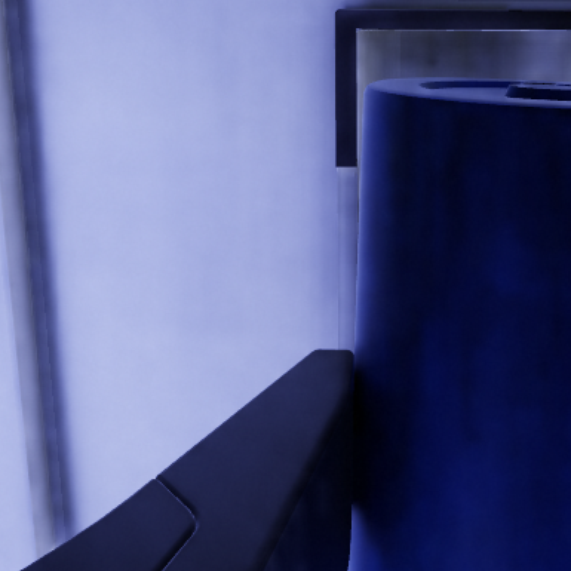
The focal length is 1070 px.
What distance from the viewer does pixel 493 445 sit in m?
0.09

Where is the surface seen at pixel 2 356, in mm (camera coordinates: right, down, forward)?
(-38, 10, 148)

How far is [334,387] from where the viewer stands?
0.09 metres

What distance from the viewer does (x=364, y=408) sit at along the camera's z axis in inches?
3.91

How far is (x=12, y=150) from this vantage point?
147 mm

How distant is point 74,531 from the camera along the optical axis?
163mm

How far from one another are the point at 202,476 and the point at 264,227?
76 mm

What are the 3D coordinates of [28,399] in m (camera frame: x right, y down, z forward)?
(-0.036, 0.016, 0.152)

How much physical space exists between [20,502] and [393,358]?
0.262 ft

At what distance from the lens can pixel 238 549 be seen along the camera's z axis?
65 millimetres

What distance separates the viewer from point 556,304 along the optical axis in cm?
8.5

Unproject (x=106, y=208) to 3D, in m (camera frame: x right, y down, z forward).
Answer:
(-0.024, -0.010, 0.150)

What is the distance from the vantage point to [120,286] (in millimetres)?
153

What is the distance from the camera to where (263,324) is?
152 mm
